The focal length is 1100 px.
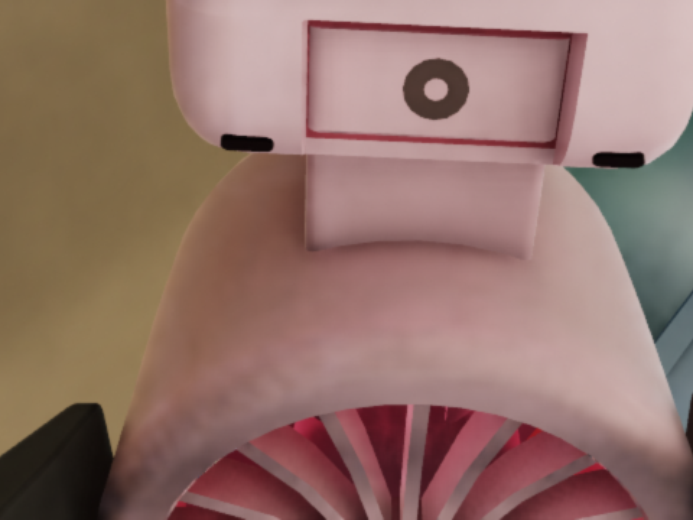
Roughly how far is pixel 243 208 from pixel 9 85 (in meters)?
0.089

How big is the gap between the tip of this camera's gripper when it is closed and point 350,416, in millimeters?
17

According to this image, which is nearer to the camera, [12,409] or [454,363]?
[454,363]

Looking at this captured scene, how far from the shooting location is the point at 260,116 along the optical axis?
0.089m

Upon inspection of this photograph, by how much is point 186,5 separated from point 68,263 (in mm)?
146

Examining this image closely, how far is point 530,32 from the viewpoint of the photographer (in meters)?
0.089

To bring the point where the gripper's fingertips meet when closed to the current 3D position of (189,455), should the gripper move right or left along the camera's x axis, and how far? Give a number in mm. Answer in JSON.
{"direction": "left", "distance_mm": 19}

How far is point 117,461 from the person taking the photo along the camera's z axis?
0.334 feet

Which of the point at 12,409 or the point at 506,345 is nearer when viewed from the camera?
the point at 506,345

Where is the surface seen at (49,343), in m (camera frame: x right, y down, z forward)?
(-0.061, 0.017, 0.228)

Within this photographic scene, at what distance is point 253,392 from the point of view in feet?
0.304

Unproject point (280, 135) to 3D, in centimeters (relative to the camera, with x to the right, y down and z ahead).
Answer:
(-0.5, -1.0, 9.1)

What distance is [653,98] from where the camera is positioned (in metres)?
0.087

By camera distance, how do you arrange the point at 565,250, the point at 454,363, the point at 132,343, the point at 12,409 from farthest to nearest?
1. the point at 132,343
2. the point at 12,409
3. the point at 565,250
4. the point at 454,363

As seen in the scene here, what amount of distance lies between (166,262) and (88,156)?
42mm

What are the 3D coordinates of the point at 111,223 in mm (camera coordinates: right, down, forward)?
(-48, -8, 229)

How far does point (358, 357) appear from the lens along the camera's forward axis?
91 millimetres

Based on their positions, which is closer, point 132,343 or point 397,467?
point 397,467

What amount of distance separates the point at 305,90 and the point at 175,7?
0.012 metres

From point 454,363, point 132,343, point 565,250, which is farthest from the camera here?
point 132,343

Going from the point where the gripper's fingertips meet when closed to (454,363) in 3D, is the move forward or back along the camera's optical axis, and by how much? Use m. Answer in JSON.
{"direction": "back", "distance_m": 0.025}

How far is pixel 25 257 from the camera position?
0.212 m

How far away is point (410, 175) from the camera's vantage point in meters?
0.100

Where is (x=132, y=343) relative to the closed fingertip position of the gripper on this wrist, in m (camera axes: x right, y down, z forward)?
(-0.054, 0.000, 0.136)

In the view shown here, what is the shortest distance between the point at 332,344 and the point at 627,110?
0.031 metres

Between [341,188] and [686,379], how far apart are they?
1209 millimetres

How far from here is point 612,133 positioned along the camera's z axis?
8.9 centimetres
